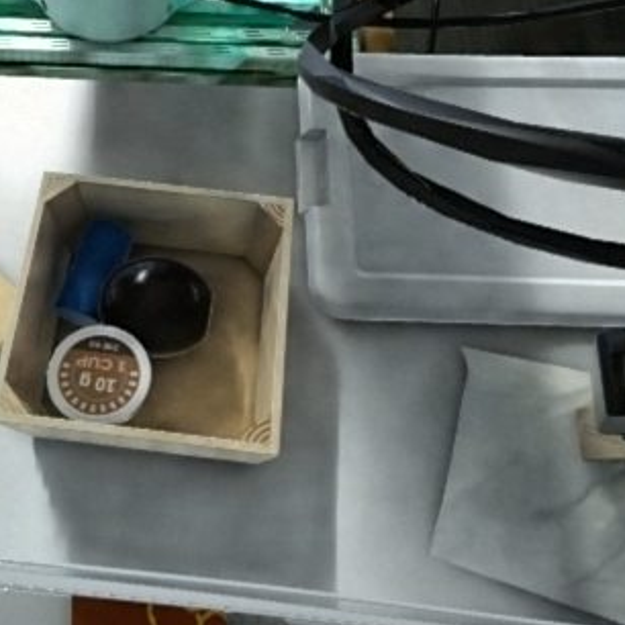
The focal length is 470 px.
Question: Find how much deeper the surface at (x=560, y=389) is than the surface at (x=17, y=295) in this image.
Answer: About 0.121 m further away.

Question: Report the depth value at the surface at (x=501, y=405).
Answer: Maybe 0.304 m.

Question: In the actual world, the surface at (x=501, y=468) is how far from the surface at (x=378, y=256)?
Answer: approx 0.140 m

Question: Can you tell how far the surface at (x=501, y=468) is from the camera?
Answer: Around 0.289 m.

Question: How distant is the surface at (x=501, y=405) from the surface at (x=333, y=137)?
Answer: Roughly 0.199 m in a straight line.

Question: How far into the scene is the surface at (x=378, y=256), counting from the camera?
Answer: Its depth is about 0.319 m.

